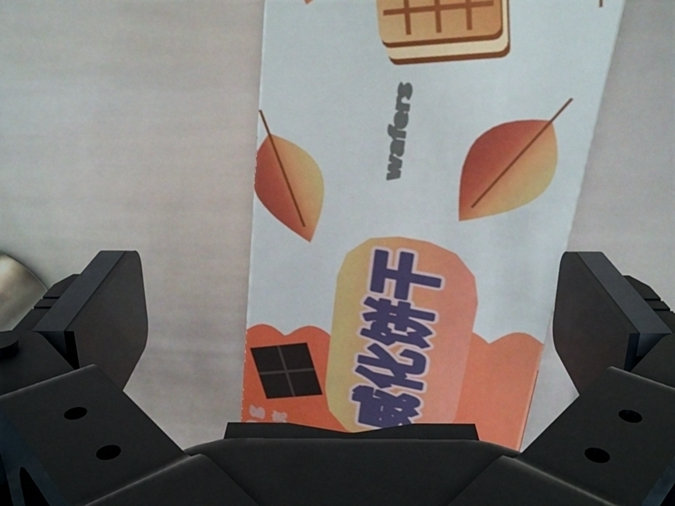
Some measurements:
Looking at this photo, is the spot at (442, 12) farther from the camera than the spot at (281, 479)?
Yes.
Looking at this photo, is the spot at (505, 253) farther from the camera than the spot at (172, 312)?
No.
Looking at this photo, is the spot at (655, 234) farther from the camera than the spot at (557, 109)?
Yes.
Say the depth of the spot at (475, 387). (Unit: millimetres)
203
